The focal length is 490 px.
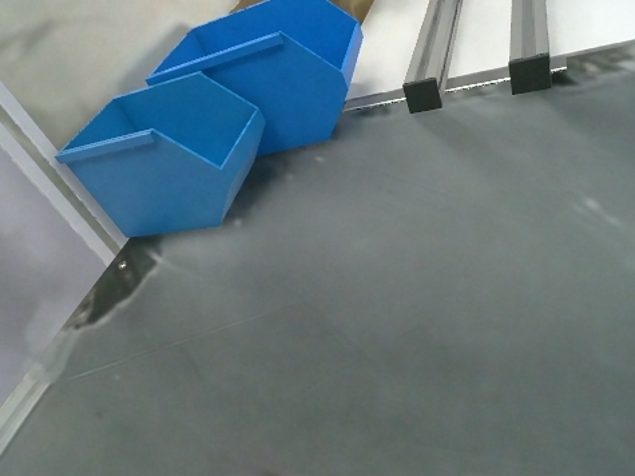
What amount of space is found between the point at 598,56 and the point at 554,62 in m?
0.036

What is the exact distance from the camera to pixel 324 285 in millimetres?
341

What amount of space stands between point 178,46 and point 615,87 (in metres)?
0.412

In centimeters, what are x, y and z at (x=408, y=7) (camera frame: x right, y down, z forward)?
(12.3, -31.4, 67.4)

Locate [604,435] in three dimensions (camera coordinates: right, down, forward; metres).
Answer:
(0.123, 0.084, 0.215)

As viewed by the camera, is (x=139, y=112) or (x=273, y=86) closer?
(x=273, y=86)

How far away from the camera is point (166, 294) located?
0.398 metres

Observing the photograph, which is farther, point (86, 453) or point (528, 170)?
point (528, 170)

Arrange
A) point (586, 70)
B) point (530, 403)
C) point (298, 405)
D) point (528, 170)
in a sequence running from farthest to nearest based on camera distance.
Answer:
point (586, 70) → point (528, 170) → point (298, 405) → point (530, 403)

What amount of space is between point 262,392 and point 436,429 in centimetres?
10.5

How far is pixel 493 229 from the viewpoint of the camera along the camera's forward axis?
12.76 inches

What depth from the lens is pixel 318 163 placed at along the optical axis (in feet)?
1.514

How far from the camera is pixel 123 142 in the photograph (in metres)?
0.391

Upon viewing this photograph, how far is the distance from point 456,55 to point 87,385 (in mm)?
465

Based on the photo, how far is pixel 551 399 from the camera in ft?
0.767

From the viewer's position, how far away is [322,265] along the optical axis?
1.171 ft

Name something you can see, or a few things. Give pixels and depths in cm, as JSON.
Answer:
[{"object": "blue bin", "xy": [129, 158], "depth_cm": 40.8}]

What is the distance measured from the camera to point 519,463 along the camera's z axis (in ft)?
0.717
